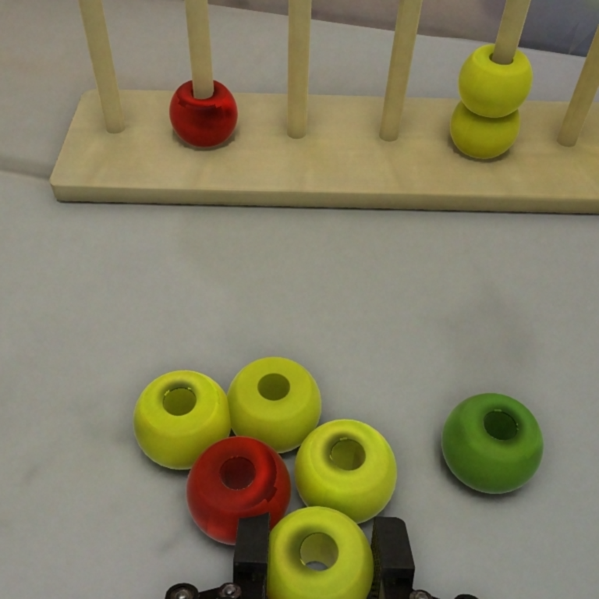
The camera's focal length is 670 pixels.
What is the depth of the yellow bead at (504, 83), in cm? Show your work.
Actual size ≈ 2.8 cm
Endpoints: (459, 74), (531, 89)
Size in the image = √((531 - 459)² + (89 - 74)²) = 74 px
Distance = focal length · actual size / size in the image = 670 · 2.8 / 74 = 25.4 cm
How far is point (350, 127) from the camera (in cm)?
29.4
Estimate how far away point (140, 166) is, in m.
0.27
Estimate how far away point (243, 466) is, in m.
0.18
